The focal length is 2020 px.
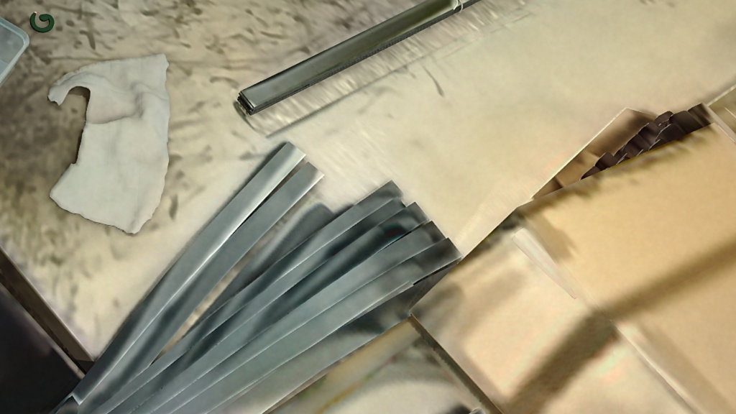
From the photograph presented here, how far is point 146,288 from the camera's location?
2.86 meters

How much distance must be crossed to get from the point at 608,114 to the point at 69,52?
34.56 inches

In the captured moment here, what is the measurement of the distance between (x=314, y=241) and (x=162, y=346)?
0.30 meters

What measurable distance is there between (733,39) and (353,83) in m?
0.71

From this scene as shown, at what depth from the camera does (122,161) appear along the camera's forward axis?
295.4 cm

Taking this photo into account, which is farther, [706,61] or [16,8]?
[706,61]

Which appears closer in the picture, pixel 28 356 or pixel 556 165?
pixel 28 356

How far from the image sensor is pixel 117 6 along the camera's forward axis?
10.258 ft

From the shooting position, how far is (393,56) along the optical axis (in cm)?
323.1

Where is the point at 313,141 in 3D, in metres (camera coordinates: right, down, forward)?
(-0.084, -0.099, 3.090)

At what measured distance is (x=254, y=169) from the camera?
3.03 m

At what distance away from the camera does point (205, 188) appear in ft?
9.80

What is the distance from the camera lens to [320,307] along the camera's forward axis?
2.91 metres

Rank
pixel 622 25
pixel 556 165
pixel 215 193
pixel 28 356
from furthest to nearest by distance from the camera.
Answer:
pixel 622 25
pixel 556 165
pixel 215 193
pixel 28 356

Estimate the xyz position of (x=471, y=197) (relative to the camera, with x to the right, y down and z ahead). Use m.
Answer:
(0.160, -0.015, 3.117)

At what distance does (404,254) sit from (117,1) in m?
0.60

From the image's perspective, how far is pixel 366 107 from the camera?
124.30 inches
